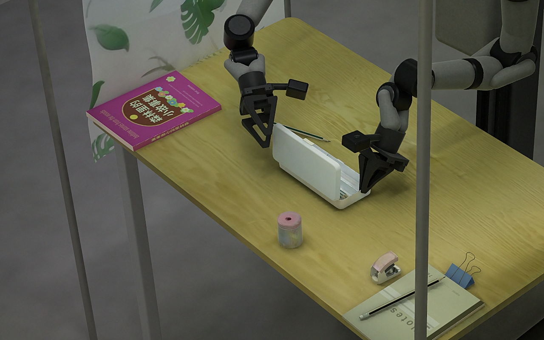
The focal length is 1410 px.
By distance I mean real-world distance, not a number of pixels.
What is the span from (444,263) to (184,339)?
1.11 m

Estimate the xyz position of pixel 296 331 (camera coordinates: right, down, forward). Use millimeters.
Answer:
(62, 415, 3608)

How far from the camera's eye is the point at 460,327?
2537mm

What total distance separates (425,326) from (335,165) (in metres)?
0.56

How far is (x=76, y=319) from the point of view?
3687 millimetres

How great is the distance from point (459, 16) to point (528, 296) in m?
0.75

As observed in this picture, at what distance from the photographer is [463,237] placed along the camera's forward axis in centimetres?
273.2

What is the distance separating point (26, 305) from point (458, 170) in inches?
54.41

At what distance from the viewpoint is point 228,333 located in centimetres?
361.6

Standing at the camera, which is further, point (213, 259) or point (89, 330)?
point (213, 259)

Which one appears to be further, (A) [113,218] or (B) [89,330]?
(A) [113,218]

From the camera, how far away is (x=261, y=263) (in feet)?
12.55

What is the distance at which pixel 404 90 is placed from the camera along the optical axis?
277.7 cm

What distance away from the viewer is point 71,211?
3.35m

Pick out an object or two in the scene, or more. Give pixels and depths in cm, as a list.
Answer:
- blue binder clip (453, 272): 263.6 cm
- pink mini stapler (388, 267): 263.8 cm
- black pencil (399, 298): 258.1 cm
- magenta book (150, 123): 306.9 cm
- white pencil case (293, 152): 284.9 cm

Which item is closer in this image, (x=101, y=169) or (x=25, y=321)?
(x=25, y=321)

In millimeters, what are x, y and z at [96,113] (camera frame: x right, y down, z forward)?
(-388, -125, 3111)

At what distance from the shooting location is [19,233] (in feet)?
13.07
